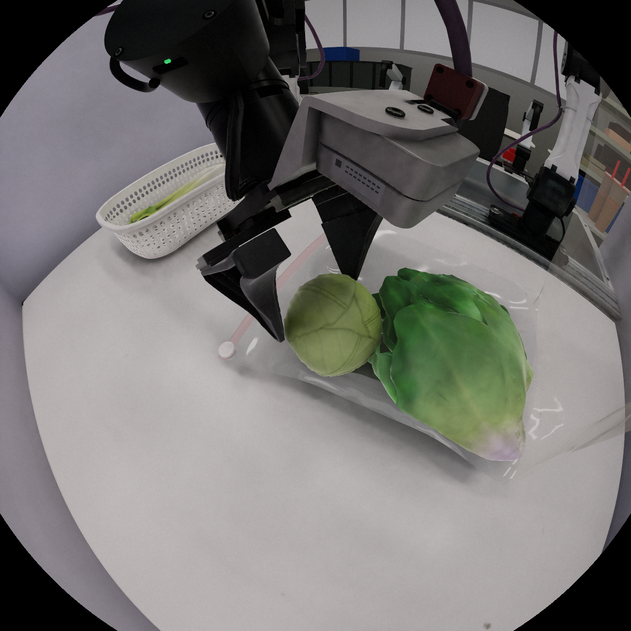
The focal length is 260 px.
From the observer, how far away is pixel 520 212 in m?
0.45

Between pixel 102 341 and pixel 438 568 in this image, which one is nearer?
pixel 438 568

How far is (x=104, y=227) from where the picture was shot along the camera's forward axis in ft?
0.95

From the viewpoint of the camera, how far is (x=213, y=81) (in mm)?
70

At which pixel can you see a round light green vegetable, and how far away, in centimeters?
(346,338), 18.7 centimeters

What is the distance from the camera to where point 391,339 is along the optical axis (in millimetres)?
193

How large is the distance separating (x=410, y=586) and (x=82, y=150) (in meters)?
0.93

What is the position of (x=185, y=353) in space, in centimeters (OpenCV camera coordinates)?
(-14.2, 4.2, 25.5)

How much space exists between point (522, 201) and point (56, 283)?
1.17 m

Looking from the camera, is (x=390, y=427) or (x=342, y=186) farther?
(x=390, y=427)

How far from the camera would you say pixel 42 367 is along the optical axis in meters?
0.23

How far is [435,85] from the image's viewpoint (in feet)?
0.19

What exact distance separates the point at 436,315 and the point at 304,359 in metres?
0.10

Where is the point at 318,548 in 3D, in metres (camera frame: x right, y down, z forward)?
(0.003, 0.185, 0.144)

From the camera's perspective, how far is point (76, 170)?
0.36m

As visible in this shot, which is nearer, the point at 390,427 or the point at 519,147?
the point at 390,427

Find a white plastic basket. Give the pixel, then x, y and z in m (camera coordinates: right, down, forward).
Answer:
(179, 202), at (-0.189, -0.157, 0.300)

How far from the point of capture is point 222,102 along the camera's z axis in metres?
0.10

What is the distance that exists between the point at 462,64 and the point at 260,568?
31.3cm

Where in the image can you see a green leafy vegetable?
[448,342]
